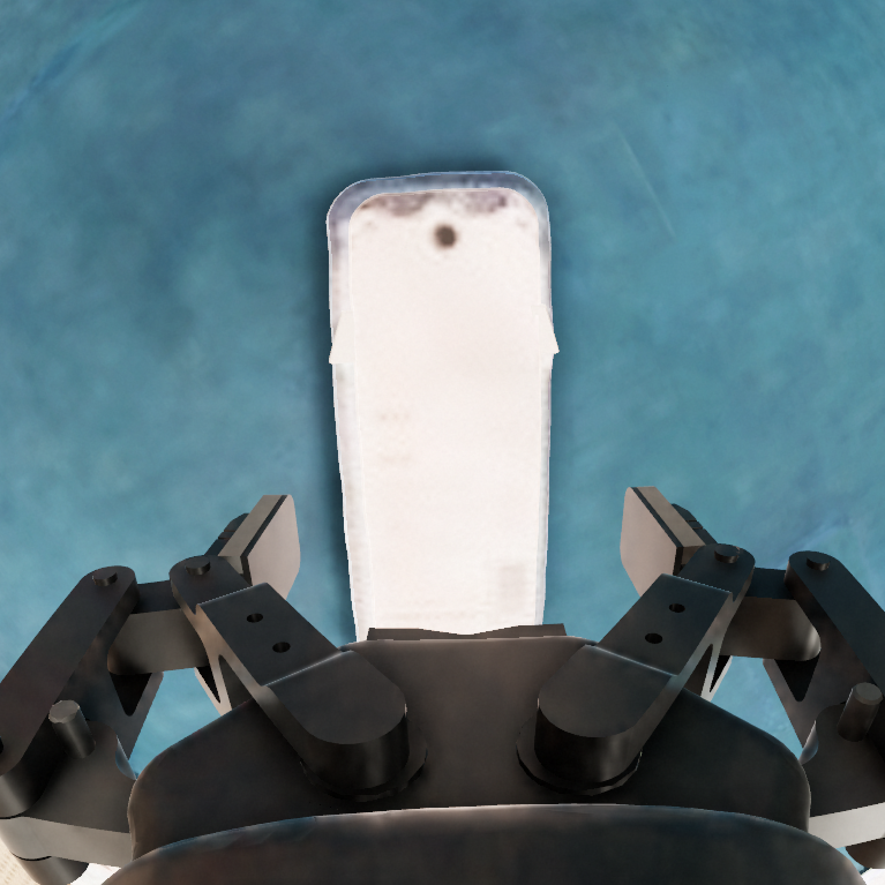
aim check on the phone case package at pixel (472, 410), tolerance 5 centimeters
Format: JSON -> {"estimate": true}
The spot at (377, 616) — how much sideways and how much up or down to line up? Report lengths in cm. Format: JSON Positive means right and up. -> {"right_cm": -2.7, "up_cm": -5.2}
Which way is the spot at (427, 148) from the hand, and how far along each of the hand's axes? Report lengths in cm. Format: JSON Use signs: + is right and up and forward. -> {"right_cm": -1.0, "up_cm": 10.4, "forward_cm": 4.8}
What planar move lines the claw up with the spot at (870, 34), no forward motion? Report lengths in cm. Format: JSON Count right and up as positive. -> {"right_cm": 16.8, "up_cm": 17.8}
Determine if the end effector, advanced 4.4 centimeters along its pointing direction, would still be short of the phone case package at pixel (472, 410). Format: JSON -> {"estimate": false}
